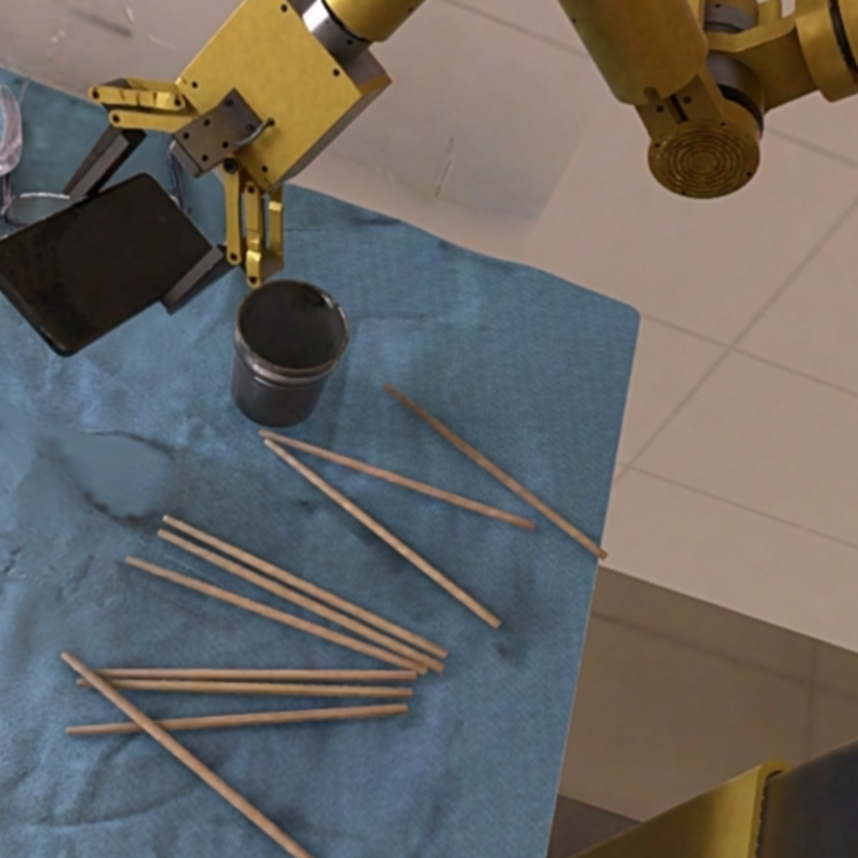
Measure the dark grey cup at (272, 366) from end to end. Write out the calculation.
Actual size ≈ 12.0 cm
Opposite edges: (247, 418), (312, 284)
Size in pixels = sqrt((312 - 247)^2 + (418 - 284)^2) = 149 px
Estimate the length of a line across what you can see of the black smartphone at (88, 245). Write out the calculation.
Actual size ≈ 8.4 cm
Opposite edges: (64, 207), (134, 318)
Size in pixels = sqrt((134 - 64)^2 + (318 - 207)^2) = 131 px
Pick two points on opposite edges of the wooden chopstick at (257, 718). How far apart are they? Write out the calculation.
Actual size ≈ 17.4 cm
Opposite edges: (157, 725), (407, 708)
Size in pixels = sqrt((407 - 157)^2 + (725 - 708)^2) = 251 px
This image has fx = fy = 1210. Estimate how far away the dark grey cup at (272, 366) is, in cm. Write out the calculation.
Depth = focal length * actual size / size in pixels = 1210 * 12.0 / 149 = 97.4 cm
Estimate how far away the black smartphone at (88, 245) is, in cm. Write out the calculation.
Depth = focal length * actual size / size in pixels = 1210 * 8.4 / 131 = 77.6 cm
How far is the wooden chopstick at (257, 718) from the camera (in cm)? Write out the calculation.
Depth = focal length * actual size / size in pixels = 1210 * 17.4 / 251 = 83.9 cm
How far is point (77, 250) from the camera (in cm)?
76.4
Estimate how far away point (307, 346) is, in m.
0.964
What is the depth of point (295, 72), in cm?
67.8
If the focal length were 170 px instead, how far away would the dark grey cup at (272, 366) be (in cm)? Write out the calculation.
Depth = focal length * actual size / size in pixels = 170 * 12.0 / 149 = 13.7 cm
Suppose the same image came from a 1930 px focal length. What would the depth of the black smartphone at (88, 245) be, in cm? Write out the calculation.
Depth = focal length * actual size / size in pixels = 1930 * 8.4 / 131 = 123.8 cm
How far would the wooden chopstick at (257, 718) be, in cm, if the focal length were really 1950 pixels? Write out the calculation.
Depth = focal length * actual size / size in pixels = 1950 * 17.4 / 251 = 135.2 cm
